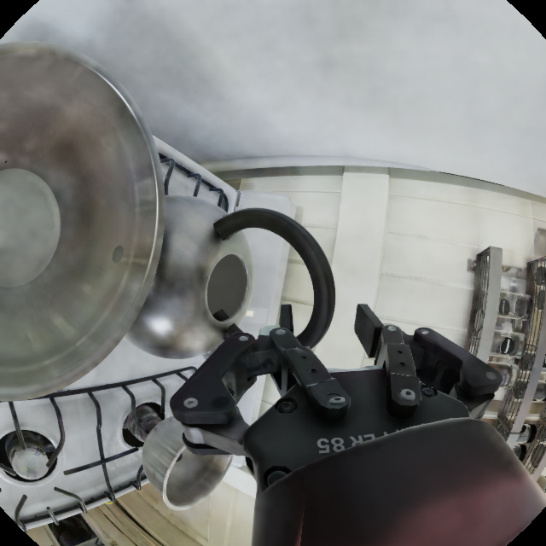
Is the black burner grate at x=171, y=167 at less than 40 centimetres from the camera? -> Yes
Is the spot at x=242, y=118 at less than 60 centimetres from the camera? -> Yes
Is the spot at x=0, y=286 at less than 5.3 centimetres from the camera? -> No
